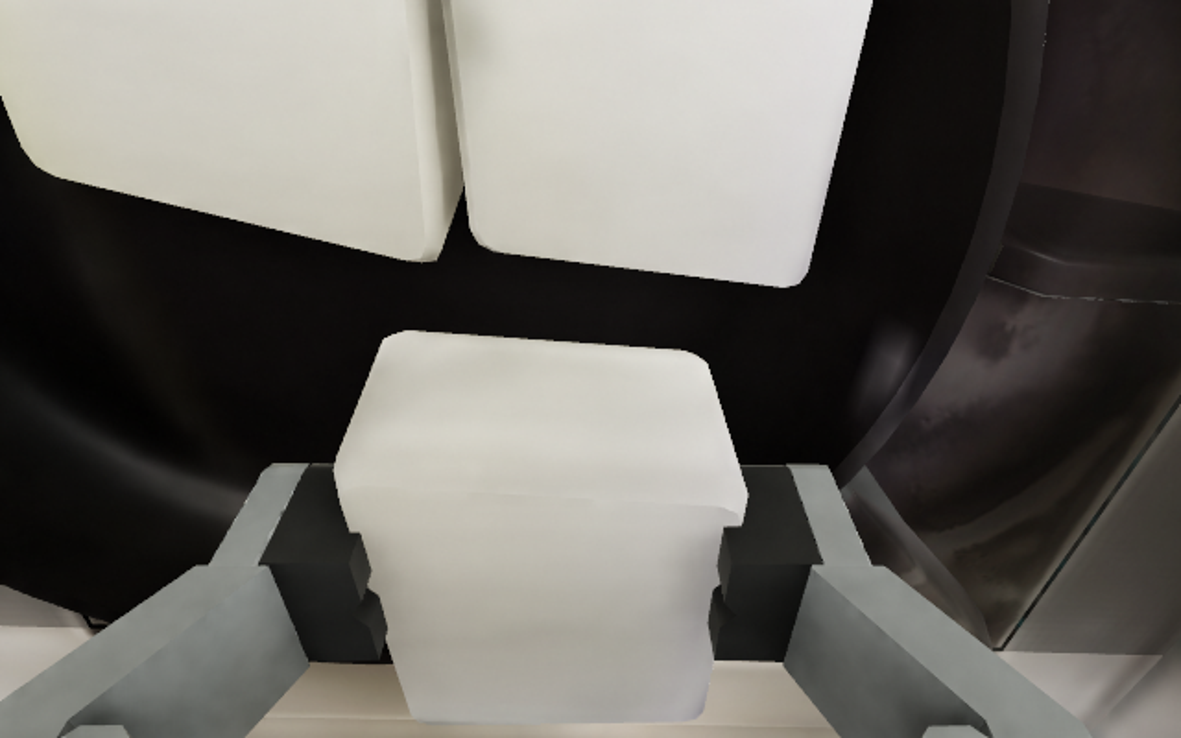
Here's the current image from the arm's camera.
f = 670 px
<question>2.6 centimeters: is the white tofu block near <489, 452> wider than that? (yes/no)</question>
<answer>Yes.</answer>
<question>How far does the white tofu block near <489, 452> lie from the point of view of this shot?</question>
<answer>Approx. 7.2 centimeters.</answer>
